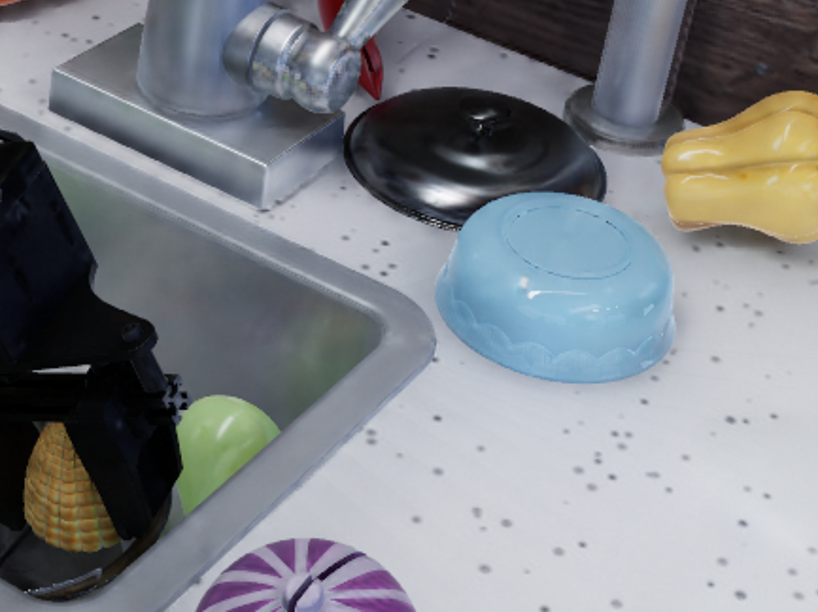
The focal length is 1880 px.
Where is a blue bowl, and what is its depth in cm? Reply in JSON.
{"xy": [565, 323], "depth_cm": 56.2}
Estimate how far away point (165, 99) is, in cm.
63.8
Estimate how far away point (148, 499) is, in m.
0.54
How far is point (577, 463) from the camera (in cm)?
53.9
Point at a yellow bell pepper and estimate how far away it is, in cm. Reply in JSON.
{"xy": [792, 174], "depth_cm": 61.5}
